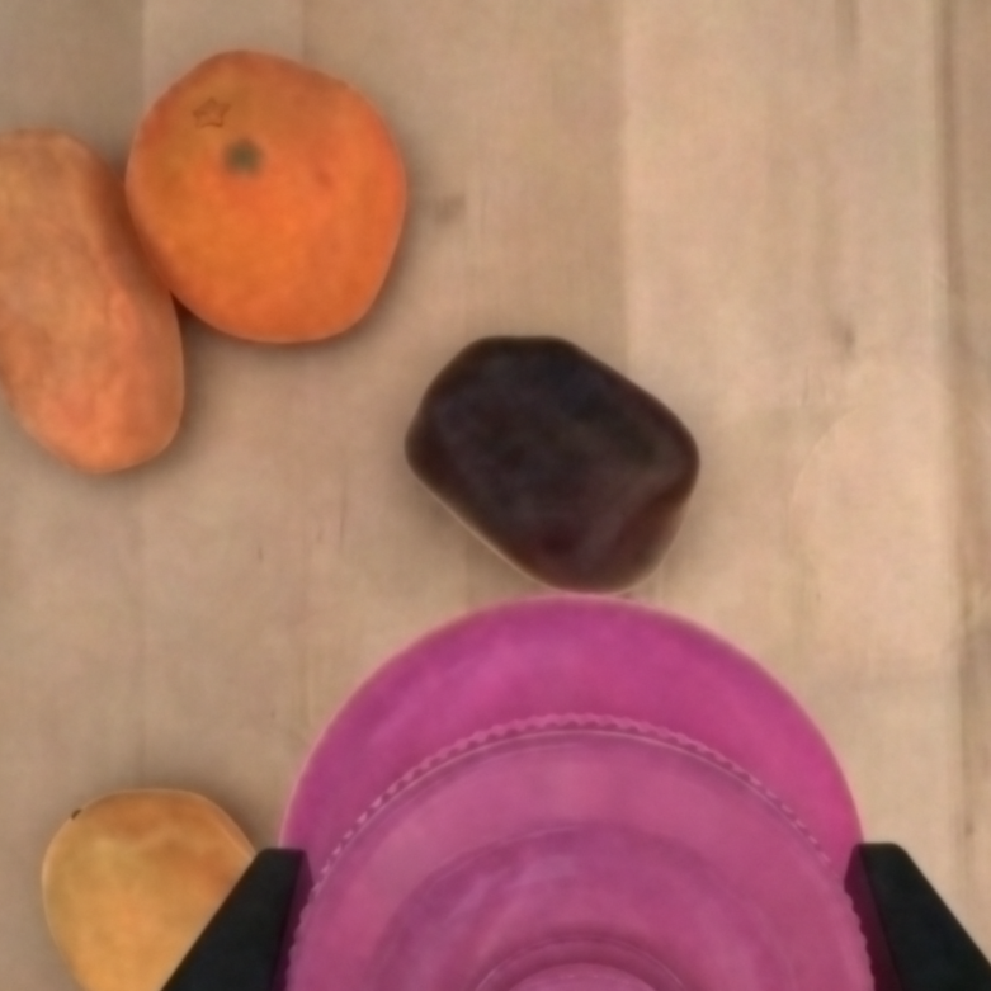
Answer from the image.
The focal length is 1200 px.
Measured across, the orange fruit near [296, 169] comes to 2.7 in.
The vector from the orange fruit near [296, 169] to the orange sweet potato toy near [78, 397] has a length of 3.1 in.
